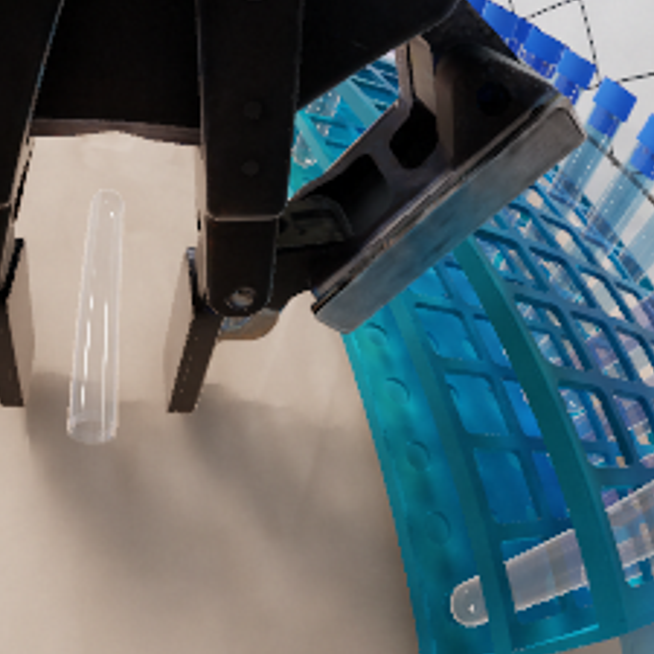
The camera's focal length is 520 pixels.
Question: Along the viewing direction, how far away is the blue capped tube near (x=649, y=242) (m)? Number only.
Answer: 0.163

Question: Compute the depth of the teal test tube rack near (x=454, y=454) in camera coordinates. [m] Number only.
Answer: 0.117

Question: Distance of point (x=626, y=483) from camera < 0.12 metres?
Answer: yep

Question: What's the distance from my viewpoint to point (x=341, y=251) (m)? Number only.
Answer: 0.092

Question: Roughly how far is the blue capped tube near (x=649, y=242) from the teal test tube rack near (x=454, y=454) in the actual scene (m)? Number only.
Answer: 0.117

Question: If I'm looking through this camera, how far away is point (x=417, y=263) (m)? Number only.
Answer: 0.090

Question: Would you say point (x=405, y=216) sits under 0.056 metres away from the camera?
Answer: nope

